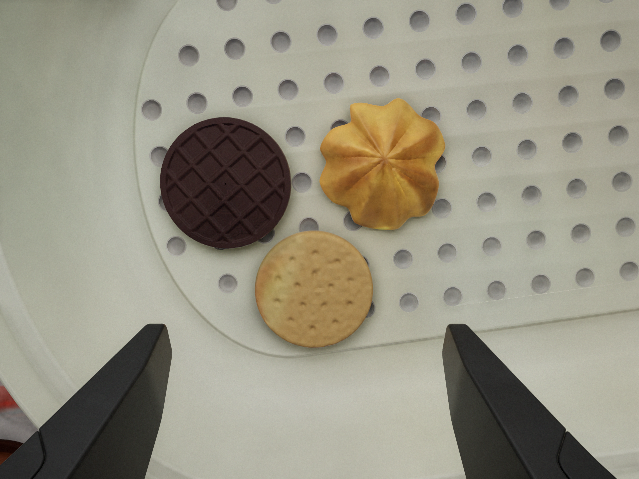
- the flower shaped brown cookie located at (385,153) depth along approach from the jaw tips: 7 centimetres.
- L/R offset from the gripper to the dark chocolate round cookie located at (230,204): 3 centimetres to the left.
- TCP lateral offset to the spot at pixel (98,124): 7 centimetres to the left.
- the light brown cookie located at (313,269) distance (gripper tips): 6 centimetres.
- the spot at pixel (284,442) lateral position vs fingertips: 1 centimetre to the left.
